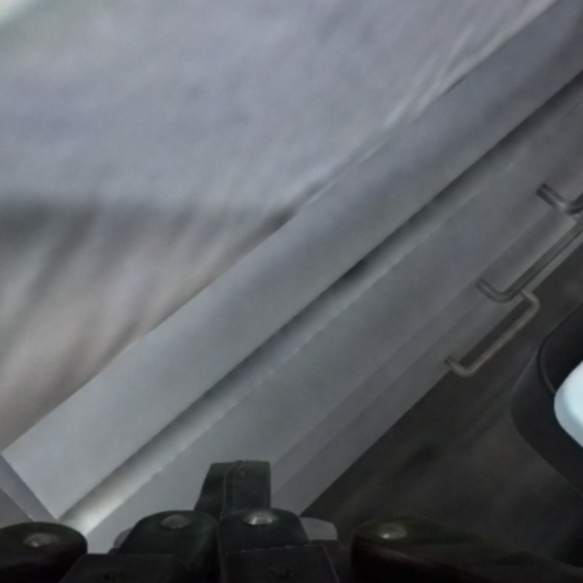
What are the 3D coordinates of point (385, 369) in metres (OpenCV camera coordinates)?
(0.067, 0.055, 0.653)

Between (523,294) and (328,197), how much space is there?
52.0cm

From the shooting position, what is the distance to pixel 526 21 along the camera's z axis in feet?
1.06

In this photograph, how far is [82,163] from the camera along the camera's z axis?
0.19m

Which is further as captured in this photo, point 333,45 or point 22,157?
point 333,45

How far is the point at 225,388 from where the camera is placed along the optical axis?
0.41 metres

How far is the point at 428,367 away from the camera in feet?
2.54

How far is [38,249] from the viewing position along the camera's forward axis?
202 millimetres

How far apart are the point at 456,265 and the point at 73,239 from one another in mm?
356

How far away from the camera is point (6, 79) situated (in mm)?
160

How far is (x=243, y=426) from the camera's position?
0.44 m

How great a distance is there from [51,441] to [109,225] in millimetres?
135

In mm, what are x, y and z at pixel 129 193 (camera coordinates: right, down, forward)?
(-38, -23, 213)

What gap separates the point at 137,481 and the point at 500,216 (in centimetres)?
26.3

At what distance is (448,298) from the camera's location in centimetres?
57.7

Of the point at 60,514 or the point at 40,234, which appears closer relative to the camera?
the point at 40,234

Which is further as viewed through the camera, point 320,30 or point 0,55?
point 320,30
